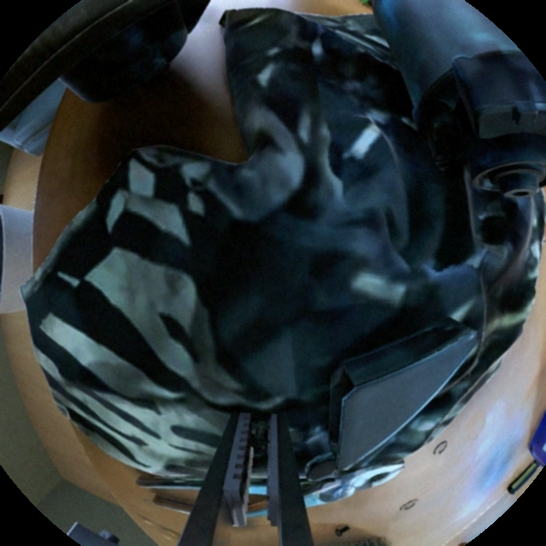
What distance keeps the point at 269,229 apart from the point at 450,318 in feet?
0.25

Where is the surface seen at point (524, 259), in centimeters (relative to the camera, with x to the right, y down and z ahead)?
(12.7, -0.7, 6.5)

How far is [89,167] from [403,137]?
0.498 feet

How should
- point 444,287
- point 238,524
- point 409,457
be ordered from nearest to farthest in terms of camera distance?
1. point 238,524
2. point 444,287
3. point 409,457

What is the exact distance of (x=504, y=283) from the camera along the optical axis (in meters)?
0.07

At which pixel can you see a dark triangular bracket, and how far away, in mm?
(399,367), 56 mm

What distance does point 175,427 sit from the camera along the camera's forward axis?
0.256 feet

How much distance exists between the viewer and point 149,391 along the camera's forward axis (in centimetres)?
7.5

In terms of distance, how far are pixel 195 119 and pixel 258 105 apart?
0.04 meters

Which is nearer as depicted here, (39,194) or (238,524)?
(238,524)

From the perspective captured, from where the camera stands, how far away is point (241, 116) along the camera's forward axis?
78mm

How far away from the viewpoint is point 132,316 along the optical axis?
79mm

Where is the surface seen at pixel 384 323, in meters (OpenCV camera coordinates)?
(0.039, 0.018, 0.072)

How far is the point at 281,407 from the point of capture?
0.08 m

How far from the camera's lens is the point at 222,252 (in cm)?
7.5

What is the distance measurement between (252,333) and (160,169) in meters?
0.07

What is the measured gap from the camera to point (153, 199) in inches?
3.03

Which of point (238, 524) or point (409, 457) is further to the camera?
point (409, 457)
